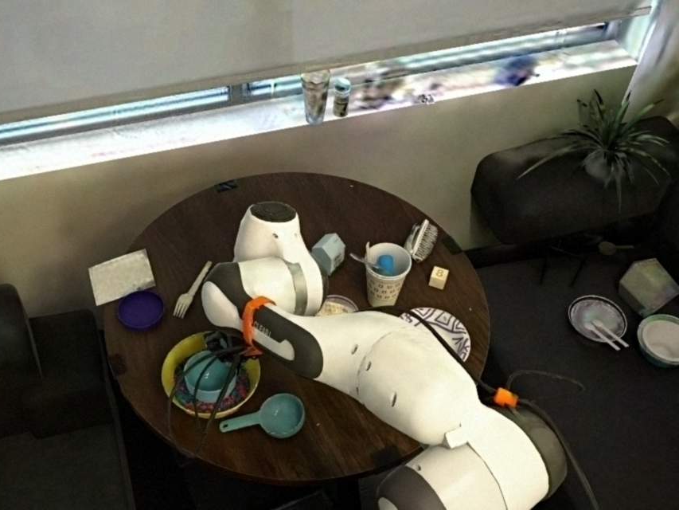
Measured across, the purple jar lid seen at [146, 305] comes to 0.09 m.
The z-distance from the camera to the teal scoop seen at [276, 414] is 1.41 m.
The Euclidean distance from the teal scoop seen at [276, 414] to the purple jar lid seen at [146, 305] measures 0.36 m.
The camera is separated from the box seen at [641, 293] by 2.42 m.
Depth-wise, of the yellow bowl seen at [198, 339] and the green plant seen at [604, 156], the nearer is the yellow bowl.
